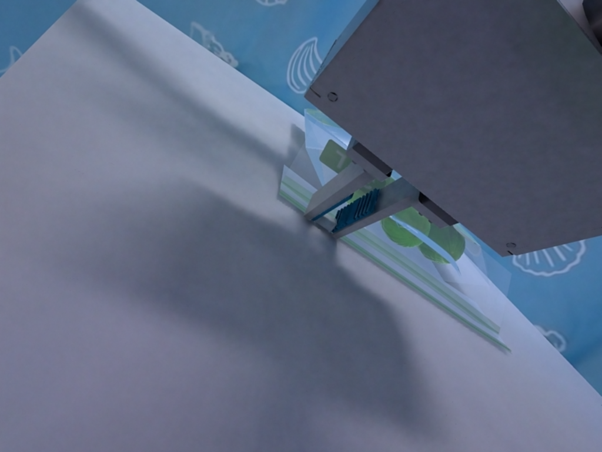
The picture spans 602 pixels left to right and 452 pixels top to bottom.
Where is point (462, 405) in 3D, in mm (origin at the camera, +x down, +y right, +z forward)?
(99, 89, 186)

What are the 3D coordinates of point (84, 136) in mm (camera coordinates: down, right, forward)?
(-40, -97, 152)

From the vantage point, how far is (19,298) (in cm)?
8.4

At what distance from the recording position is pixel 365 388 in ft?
0.471

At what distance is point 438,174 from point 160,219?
0.127m

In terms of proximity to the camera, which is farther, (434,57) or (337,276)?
(337,276)

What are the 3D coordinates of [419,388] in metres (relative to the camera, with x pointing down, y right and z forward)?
(0.082, 0.060, 0.171)

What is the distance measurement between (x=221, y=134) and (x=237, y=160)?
0.122 ft

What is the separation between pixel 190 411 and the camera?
89 mm

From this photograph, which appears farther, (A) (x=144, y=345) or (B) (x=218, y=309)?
(B) (x=218, y=309)

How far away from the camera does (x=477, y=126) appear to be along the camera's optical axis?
0.435 ft

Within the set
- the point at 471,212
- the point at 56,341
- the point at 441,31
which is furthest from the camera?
the point at 471,212

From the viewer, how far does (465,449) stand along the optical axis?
156 millimetres

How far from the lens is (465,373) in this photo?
8.73 inches

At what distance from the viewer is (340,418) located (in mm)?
121

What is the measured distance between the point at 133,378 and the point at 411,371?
0.142 meters

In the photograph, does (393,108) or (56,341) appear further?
(393,108)

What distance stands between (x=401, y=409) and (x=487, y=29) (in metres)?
0.149

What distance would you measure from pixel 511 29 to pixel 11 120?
179 millimetres

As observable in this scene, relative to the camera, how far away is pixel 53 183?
0.390 ft

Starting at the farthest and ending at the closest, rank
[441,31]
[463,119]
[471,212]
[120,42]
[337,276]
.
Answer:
[120,42]
[337,276]
[471,212]
[463,119]
[441,31]

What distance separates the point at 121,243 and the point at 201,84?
27.9cm

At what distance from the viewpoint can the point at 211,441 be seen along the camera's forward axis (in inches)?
3.42
